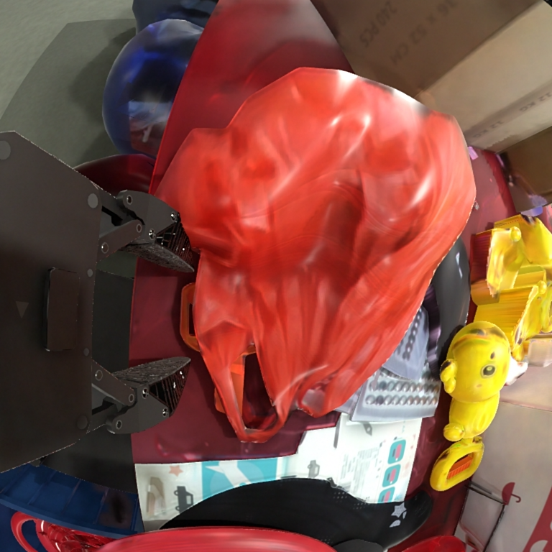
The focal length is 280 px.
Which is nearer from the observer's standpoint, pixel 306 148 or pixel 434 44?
pixel 306 148

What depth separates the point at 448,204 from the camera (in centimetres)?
16.7

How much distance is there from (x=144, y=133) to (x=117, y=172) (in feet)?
0.525

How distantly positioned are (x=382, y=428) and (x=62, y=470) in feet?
2.622

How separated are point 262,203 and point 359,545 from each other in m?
0.379

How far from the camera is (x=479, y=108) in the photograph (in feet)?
0.808

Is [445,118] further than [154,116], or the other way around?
[154,116]

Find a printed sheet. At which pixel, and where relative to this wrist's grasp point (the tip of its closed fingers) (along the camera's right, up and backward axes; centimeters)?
[376,477], offset (17.6, -19.3, -3.5)

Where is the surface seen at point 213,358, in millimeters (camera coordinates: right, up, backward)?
(-44, -58, -186)

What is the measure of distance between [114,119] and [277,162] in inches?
28.28

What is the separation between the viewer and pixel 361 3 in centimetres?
22.9

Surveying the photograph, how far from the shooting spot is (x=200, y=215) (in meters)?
0.145

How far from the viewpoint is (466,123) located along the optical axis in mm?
289

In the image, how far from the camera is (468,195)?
191 mm

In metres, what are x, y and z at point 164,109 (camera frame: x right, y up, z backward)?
(-0.290, 0.432, -0.585)

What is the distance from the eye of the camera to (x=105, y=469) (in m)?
0.491

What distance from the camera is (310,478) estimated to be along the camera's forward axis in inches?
8.26

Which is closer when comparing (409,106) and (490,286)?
(409,106)

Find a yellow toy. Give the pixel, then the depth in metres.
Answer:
(473, 361), 0.227 metres
